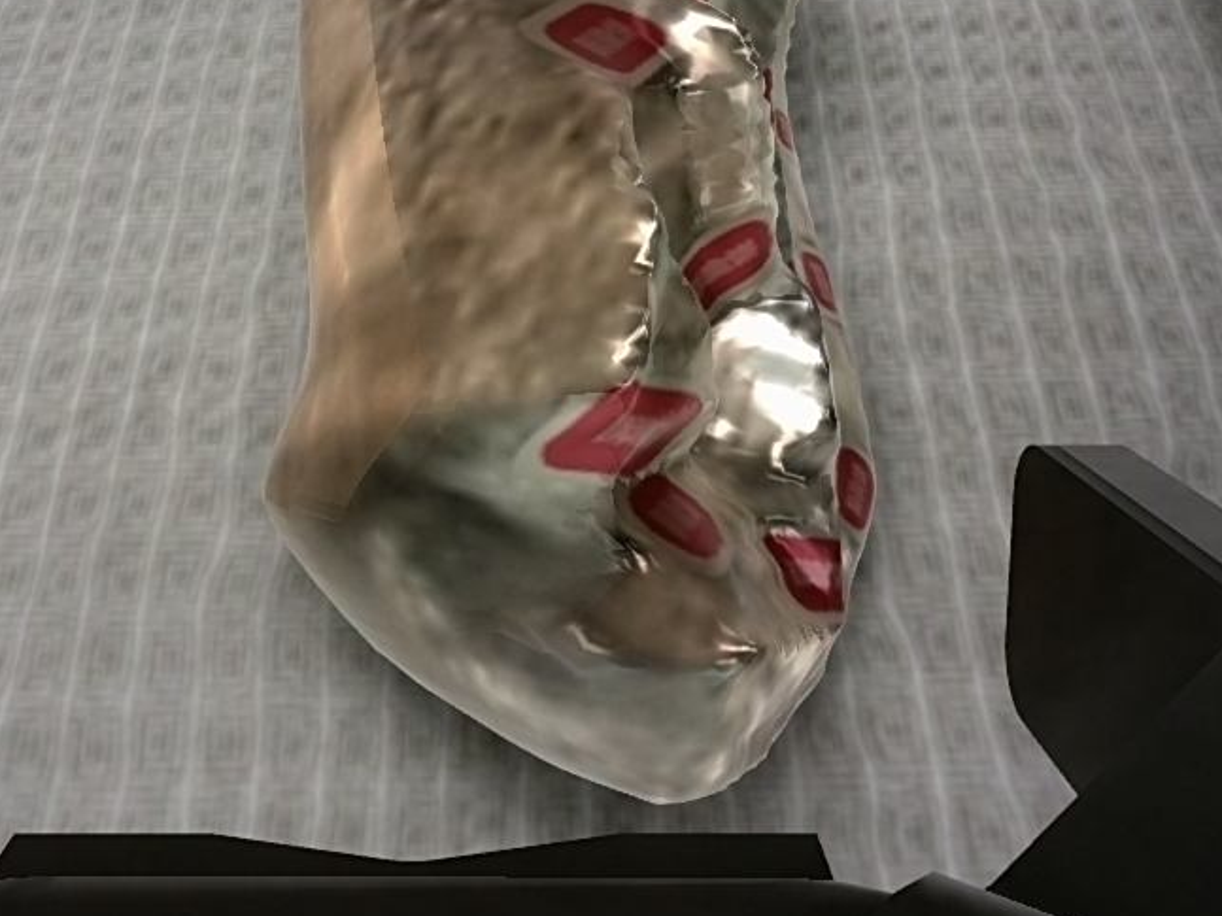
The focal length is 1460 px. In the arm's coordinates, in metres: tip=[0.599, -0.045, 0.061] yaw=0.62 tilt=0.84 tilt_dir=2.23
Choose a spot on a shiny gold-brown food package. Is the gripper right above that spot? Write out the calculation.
Shiny gold-brown food package: at (594, 442)
Spot straight below the gripper: (493, 662)
Gap right in the picture ~ 0.010 m
Gap up in the picture ~ 0.011 m
Picture right, in the arm's axes = (cos(yaw), sin(yaw)) = (cos(0.62), sin(0.62)) = (0.814, 0.581)
Picture up, in the arm's axes = (-sin(yaw), cos(yaw)) = (-0.581, 0.814)
Move = gap right * picture right + gap up * picture up = 0.010 * (0.814, 0.581) + 0.011 * (-0.581, 0.814) = (0.002, 0.015) m
Target = tip + move = (0.599, -0.045) + (0.002, 0.015) = (0.601, -0.030) m
Length of the move = sqrt(0.002**2 + 0.015**2) = 0.015 m
Lined up (within 0.02 m)? 0.015 < 0.02, so yes
